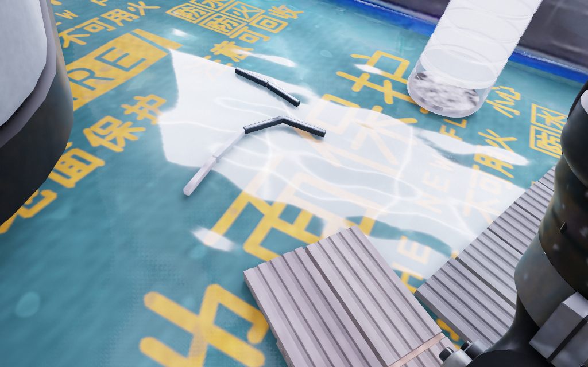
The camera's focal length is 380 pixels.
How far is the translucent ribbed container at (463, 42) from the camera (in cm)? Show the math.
Physical size ≈ 7.9 cm
Edges: (435, 26), (504, 66)
Size in pixels = sqrt((504 - 435)^2 + (66 - 26)^2) = 80 px
Depth = focal length * physical size / size in pixels = 380 * 7.9 / 80 = 37.5 cm
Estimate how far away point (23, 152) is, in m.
0.21
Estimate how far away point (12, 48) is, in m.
0.20
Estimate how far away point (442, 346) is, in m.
0.24
